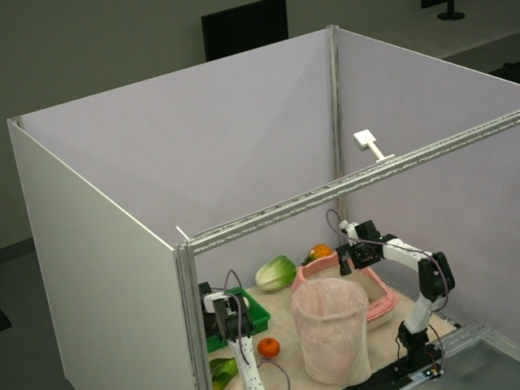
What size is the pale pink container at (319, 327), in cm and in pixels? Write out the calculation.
Real size ≈ 34.5 cm
Edges: (328, 277), (332, 383)
Size in the image = √((332 − 328)² + (383 − 277)²) = 106 px
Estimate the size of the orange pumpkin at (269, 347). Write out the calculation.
Real size ≈ 8.1 cm
Edges: (256, 347), (280, 347)
Size in the image = 280 − 256 = 24 px
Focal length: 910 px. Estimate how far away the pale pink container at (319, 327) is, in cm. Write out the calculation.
Depth = focal length × real size ÷ size in the image = 910 × 34.5 ÷ 106 = 296.2 cm
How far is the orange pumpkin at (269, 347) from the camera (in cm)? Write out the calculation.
Depth = focal length × real size ÷ size in the image = 910 × 8.1 ÷ 24 = 307.1 cm
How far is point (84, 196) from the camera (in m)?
2.400
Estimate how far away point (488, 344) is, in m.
3.088
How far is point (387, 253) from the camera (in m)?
2.923
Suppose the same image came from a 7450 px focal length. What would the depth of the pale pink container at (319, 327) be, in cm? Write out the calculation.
Depth = focal length × real size ÷ size in the image = 7450 × 34.5 ÷ 106 = 2424.8 cm
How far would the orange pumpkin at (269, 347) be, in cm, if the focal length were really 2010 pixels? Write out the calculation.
Depth = focal length × real size ÷ size in the image = 2010 × 8.1 ÷ 24 = 678.4 cm
